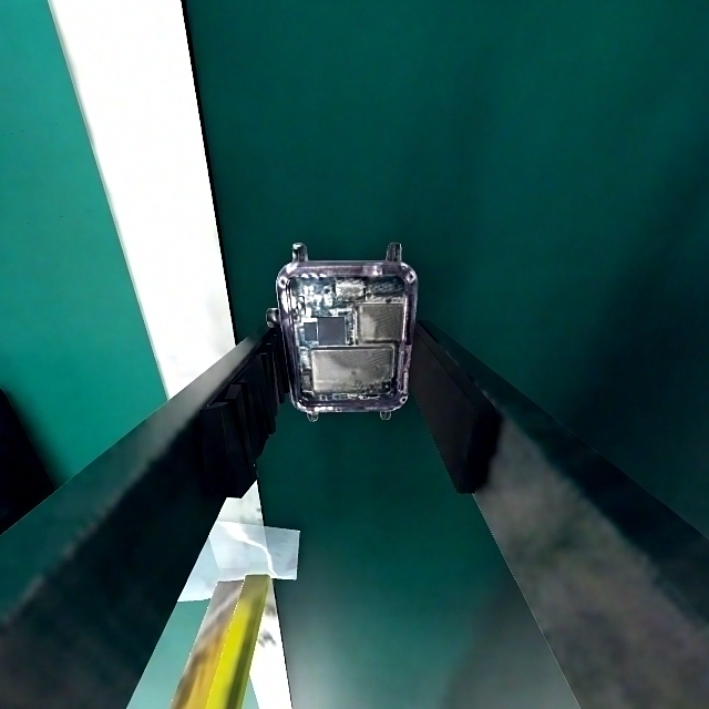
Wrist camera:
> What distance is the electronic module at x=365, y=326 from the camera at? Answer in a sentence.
From the viewpoint of this photo, the electronic module at x=365, y=326 is 7.5 centimetres away.
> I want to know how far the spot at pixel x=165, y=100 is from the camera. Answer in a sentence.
By my estimate, the spot at pixel x=165, y=100 is 8.0 centimetres from the camera.
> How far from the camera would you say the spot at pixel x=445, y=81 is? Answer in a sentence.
Looking through the camera, the spot at pixel x=445, y=81 is about 8.3 centimetres away.
